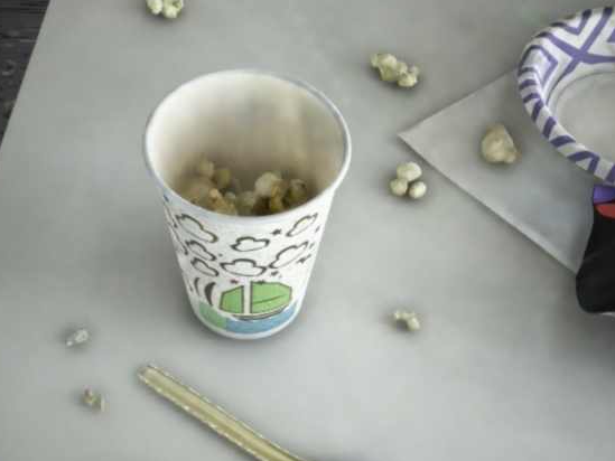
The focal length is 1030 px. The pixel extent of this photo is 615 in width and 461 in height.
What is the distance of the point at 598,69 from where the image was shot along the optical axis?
2.101 ft

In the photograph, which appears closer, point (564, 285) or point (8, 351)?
point (8, 351)

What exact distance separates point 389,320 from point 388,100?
0.520 ft

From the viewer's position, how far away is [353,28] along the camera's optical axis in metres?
0.661

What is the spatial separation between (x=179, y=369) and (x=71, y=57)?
231 mm

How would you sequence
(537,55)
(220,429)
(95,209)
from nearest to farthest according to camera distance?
(220,429) → (95,209) → (537,55)

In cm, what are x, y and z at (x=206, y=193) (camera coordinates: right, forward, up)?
(-4.7, 48.7, 1.8)

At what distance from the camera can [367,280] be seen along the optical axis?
0.541 m

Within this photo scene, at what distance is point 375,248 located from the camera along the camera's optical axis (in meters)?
0.554

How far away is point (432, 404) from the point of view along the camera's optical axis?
498 mm

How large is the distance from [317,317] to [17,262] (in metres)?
0.158

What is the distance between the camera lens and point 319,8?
0.672 metres

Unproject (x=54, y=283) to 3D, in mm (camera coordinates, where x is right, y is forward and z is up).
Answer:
(-129, 530, -27)

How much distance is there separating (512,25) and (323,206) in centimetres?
29.1

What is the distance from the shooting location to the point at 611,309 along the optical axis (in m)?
0.480

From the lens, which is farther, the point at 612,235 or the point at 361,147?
the point at 361,147

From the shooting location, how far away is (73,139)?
0.591m
